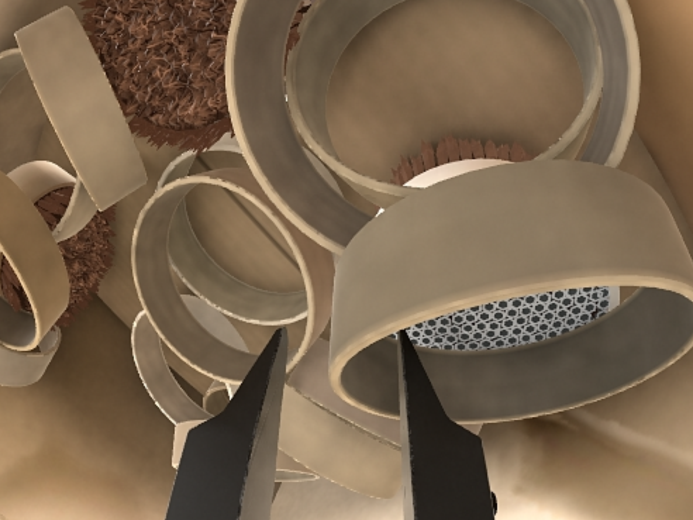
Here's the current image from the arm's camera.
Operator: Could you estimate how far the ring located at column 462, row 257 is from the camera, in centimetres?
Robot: 6.4
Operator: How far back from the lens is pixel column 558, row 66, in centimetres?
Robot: 13.4
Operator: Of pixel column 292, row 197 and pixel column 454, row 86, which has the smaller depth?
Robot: pixel column 292, row 197
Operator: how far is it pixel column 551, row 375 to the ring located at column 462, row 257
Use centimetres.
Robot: 8.6
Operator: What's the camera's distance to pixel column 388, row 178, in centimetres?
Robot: 17.8
